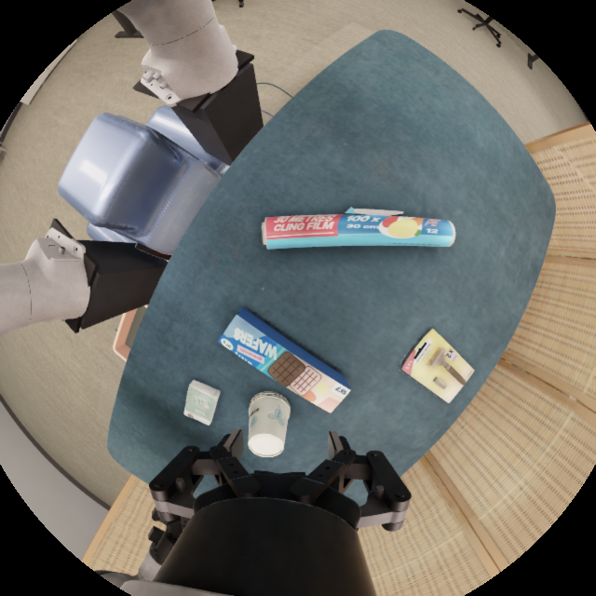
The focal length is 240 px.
the yellow razor package at (453,373) axial distance ahead of gripper:
201 millimetres
the surface at (250,216) height off gripper centerline, wrist view:
265 millimetres up
the white paper cup at (264,412) lateral position vs fingertips:
41 millimetres left
wrist image vertical delta from the gripper axis to the surface at (299,263):
197 millimetres up
vertical end effector jog to the surface at (345,267) in wrist frame:
191 millimetres up
depth at the white paper cup at (264,412):
331 millimetres
